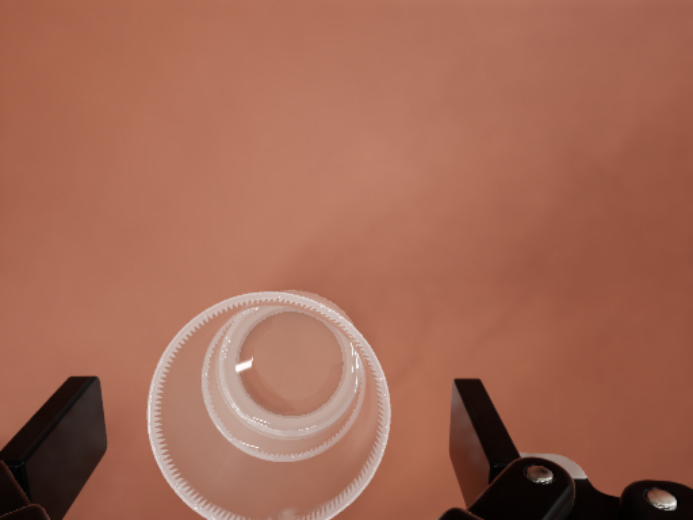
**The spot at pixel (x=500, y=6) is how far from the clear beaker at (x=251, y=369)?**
Approx. 155 millimetres.

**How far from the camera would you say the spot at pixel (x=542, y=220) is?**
Approx. 219 millimetres.

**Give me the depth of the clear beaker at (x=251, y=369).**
Approx. 189 millimetres.

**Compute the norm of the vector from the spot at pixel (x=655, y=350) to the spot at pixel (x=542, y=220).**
Approx. 63 millimetres.

